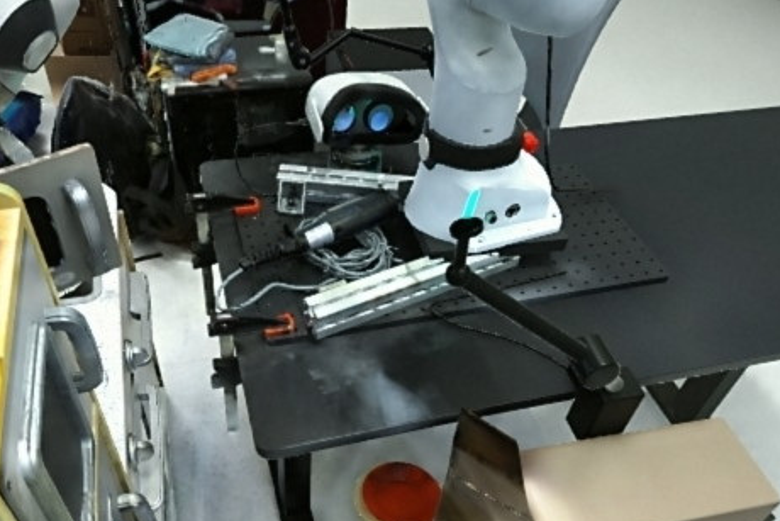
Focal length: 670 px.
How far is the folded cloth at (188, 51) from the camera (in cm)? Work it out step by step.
Physical span ≈ 24.1 cm
Endpoints: (144, 57), (231, 47)
Apparent span = sqrt((231 - 144)^2 + (57 - 47)^2) = 88 px
Depth = focal length * physical span / apparent span = 670 * 24.1 / 88 = 183.5 cm
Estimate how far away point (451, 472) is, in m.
0.78
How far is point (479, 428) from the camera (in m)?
0.71
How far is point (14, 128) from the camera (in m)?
2.32
